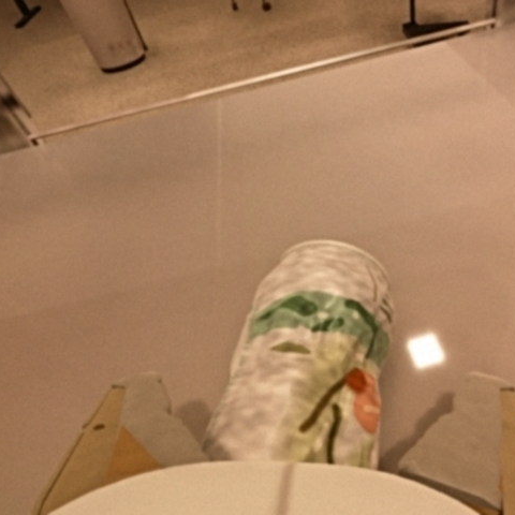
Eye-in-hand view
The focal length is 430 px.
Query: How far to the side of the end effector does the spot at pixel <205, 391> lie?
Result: 0.05m to the left
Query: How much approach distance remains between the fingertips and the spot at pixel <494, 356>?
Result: 0.04m
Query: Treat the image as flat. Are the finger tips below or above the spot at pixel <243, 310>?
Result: below
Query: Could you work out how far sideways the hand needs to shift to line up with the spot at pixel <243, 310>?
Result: 0.04m to the left
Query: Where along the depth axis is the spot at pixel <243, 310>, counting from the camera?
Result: 0.25m
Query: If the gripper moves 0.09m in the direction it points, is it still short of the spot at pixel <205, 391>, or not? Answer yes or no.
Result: no
